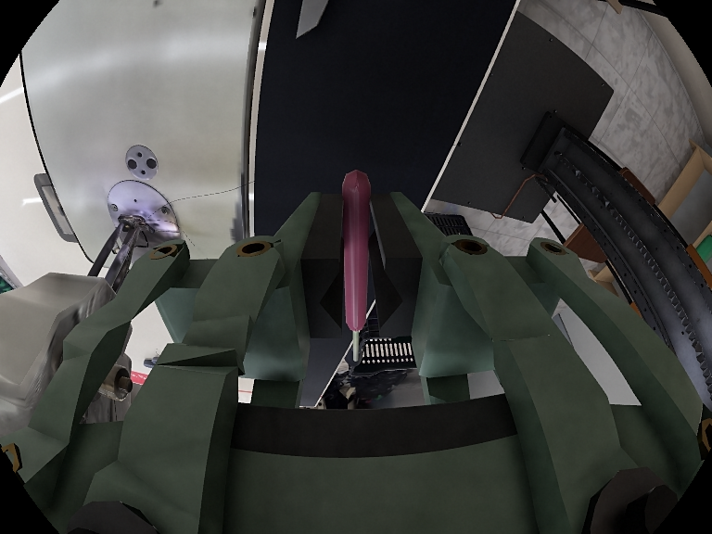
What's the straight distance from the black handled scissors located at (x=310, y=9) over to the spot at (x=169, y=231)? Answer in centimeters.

roughly 17.2 cm

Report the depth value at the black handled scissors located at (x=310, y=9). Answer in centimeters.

roughly 7.9 cm

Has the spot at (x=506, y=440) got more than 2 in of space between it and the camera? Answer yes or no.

no

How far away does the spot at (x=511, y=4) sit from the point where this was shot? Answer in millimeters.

roughly 74 mm

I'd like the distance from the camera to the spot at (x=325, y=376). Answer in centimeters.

roughly 42.5 cm

